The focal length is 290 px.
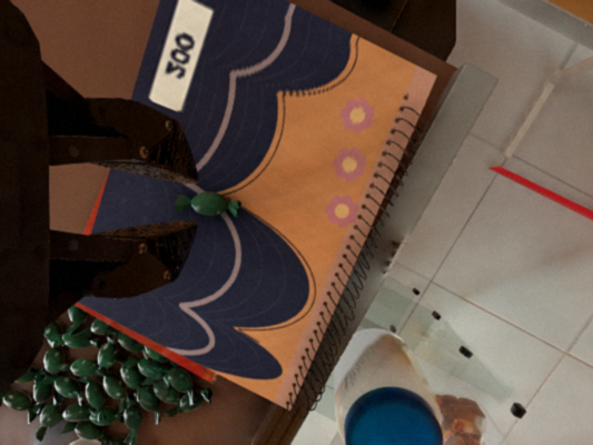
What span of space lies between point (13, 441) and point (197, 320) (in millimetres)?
283

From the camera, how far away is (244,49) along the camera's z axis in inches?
8.08

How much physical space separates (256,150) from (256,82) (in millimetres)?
47

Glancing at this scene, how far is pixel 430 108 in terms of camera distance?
237mm

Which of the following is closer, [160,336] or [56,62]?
[160,336]

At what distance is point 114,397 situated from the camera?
290 mm

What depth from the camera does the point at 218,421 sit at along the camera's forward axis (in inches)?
11.51

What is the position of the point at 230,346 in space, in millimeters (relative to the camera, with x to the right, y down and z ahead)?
(-52, 99, 234)

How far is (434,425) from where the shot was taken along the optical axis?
343 mm

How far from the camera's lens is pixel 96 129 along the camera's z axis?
10.5cm

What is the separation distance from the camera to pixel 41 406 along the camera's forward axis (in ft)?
0.988

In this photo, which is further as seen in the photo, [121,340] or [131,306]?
[121,340]

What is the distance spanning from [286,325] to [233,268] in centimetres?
6.1

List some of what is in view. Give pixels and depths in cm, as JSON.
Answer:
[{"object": "whitish jar", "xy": [363, 355], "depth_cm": 42.7}, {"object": "green candy", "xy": [117, 383], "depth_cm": 28.8}]

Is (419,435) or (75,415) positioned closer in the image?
(75,415)

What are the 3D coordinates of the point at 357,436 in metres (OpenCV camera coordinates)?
(0.075, 0.262, 0.353)

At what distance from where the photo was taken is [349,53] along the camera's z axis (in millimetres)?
198

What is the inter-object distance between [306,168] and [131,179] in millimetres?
133
